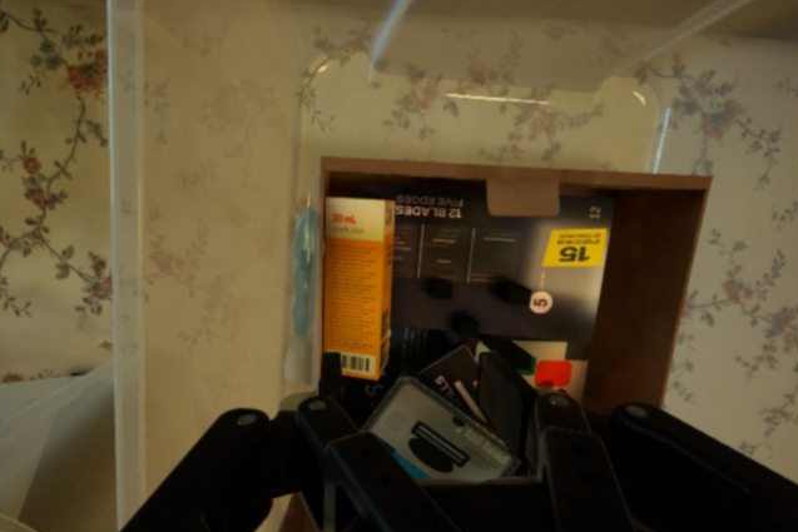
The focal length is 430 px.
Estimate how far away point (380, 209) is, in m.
0.290
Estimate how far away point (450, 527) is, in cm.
7.1
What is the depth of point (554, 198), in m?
0.293
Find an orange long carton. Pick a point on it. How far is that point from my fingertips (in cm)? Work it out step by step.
Where the fingertips would meet: at (407, 370), depth: about 16.8 cm
Orange long carton: at (360, 304), depth: about 30.8 cm
Forward = object depth - fingertip depth = 30.8 - 16.8 = 14.0 cm
Right of the fingertips: about -1.5 cm
Down from the fingertips: about -1.4 cm
Straight-line distance = sqrt(forward^2 + right^2 + down^2) = sqrt(14.0^2 + (-1.5)^2 + (-1.4)^2) = 14.1 cm
